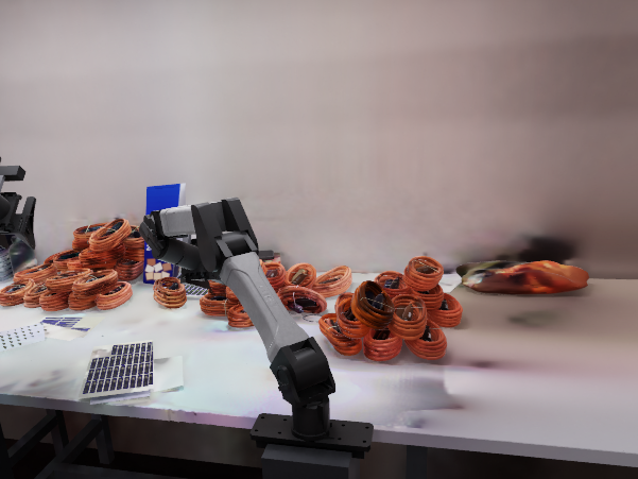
Prompt: What's the distance to the orange coil near x=362, y=301 from the camera position?
[1] 7.8 ft [2] 15.0 ft [3] 2.1 ft [4] 4.1 ft
Response: [4] 4.1 ft

Prompt: Next: the spot at x=473, y=173 or the spot at x=109, y=446, which is closer to the camera?
[1] the spot at x=473, y=173 [2] the spot at x=109, y=446
Response: [1] the spot at x=473, y=173

Prompt: Say how much deeper the spot at x=182, y=430 sits than the spot at x=294, y=359.
[1] 2.6 ft [2] 3.8 ft
Response: [2] 3.8 ft

Prompt: How much farther away does the spot at x=307, y=91 sit than the spot at x=145, y=382?
[1] 3.9 ft [2] 1.8 ft [3] 0.8 ft [4] 8.6 ft
Response: [2] 1.8 ft

Prompt: Is distance camera to the spot at x=143, y=125 smaller than 3 ft?
[1] Yes [2] No
Response: [2] No

Prompt: Find the distance between the spot at x=109, y=446 and the orange coil near x=362, y=301.
[1] 4.5 ft [2] 3.0 ft
Response: [1] 4.5 ft

